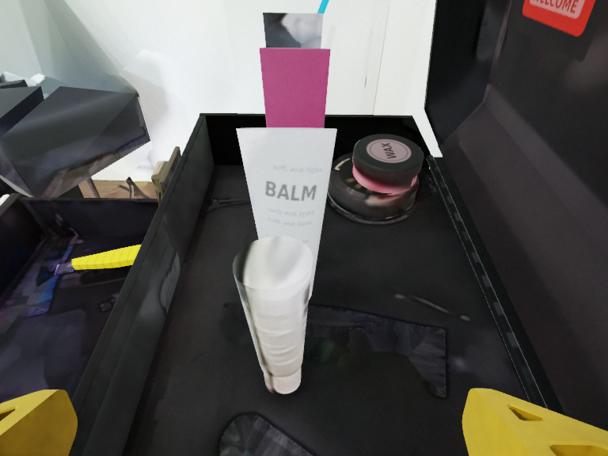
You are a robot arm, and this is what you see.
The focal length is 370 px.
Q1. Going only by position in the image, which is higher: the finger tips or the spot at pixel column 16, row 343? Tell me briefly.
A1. The spot at pixel column 16, row 343 is higher in the image.

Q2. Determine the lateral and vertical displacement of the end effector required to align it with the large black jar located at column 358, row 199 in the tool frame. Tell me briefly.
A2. Move 55 mm right and 45 mm down.

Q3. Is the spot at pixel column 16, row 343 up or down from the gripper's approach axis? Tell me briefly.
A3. It's down in the gripper's frame.

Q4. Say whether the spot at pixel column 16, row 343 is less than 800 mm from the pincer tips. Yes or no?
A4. yes

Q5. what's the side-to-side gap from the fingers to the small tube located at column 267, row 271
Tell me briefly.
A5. Estimate: 6 mm left.

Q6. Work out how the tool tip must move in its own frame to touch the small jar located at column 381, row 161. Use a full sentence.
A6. It's 74 mm right, 15 mm down and 246 mm forward in the gripper's frame.

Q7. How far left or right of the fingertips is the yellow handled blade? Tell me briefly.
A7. Around 182 mm left.

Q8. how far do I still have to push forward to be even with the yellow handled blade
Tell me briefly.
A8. 263 mm.

